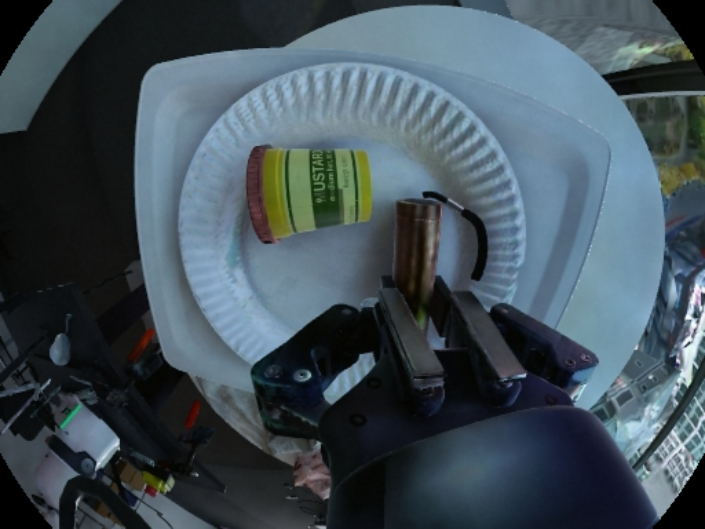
Estimate the camera's range to the small yellow tub located at [328, 181]. Report lengths in centimetres.
=> Approximately 11.6 cm.
Is the small bronze torch located at [417, 273] less than 6 cm from the camera?
=> no
dist the small yellow tub located at [328, 181] to the small bronze torch located at [417, 273], in centimetres?
=> 6.7 cm
Compute the depth of the surface at [346, 389] in camera coordinates. Report lengths in centimetres.
=> Maybe 19.8 cm.
What's the distance from my viewpoint to the surface at [240, 364], in centimetres?
=> Looks like 21.2 cm.
Is the separation between the surface at [590, 233] and the camera under 9.3 cm?
=> no
When you look at this photo, can you tell me which of the two, the surface at [620, 349] or the surface at [526, 216], is positioned farther away from the camera that took it?
=> the surface at [620, 349]
Could you check if the surface at [185, 441] is closer to the camera than 76 cm?
=> yes
